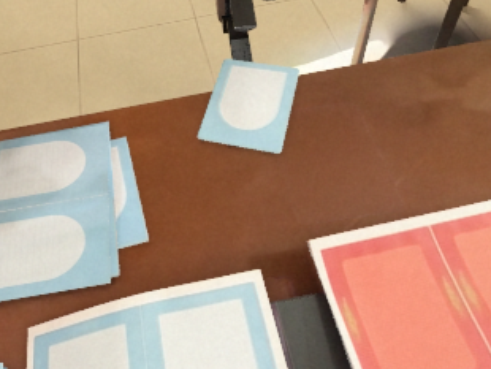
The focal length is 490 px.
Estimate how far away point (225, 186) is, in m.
0.52
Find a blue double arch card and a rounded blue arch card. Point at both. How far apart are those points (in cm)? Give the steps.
Blue double arch card: pixel (43, 252), depth ≈ 48.1 cm
Rounded blue arch card: pixel (243, 117), depth ≈ 57.1 cm
Offset in the image plane ≈ 24.6 cm
Depth offset = 57.1 - 48.1 = 9.0 cm
Total distance = √(offset in the image plane² + depth offset²) = √(24.6² + 9.0²) = 26.2 cm
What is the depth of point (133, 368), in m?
0.38
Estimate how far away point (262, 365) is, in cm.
37.4
